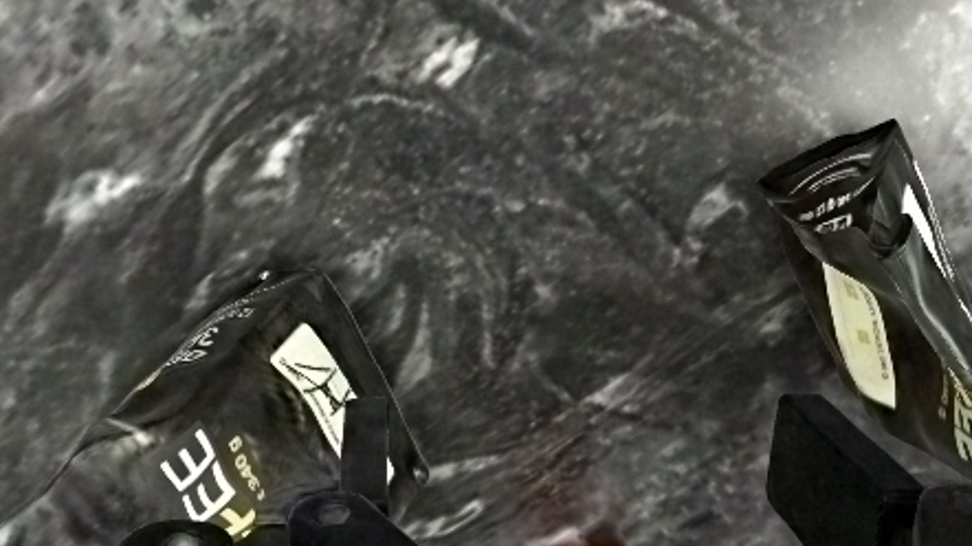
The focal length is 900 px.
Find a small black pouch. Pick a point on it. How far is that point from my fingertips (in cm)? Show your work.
Where the fingertips would meet: pixel (572, 425), depth ≈ 17.2 cm
Small black pouch: pixel (856, 208), depth ≈ 39.5 cm
Ahead = object depth − fingertip depth = 39.5 − 17.2 = 22.3 cm
Right of the fingertips ≈ 16.7 cm
Down from the fingertips ≈ -7.7 cm
Total distance = √(ahead² + right² + down²) = √(22.3² + 16.7² + (-7.7)²) = 28.9 cm
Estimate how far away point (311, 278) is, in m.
0.43
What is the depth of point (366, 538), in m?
0.11
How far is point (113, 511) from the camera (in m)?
0.35
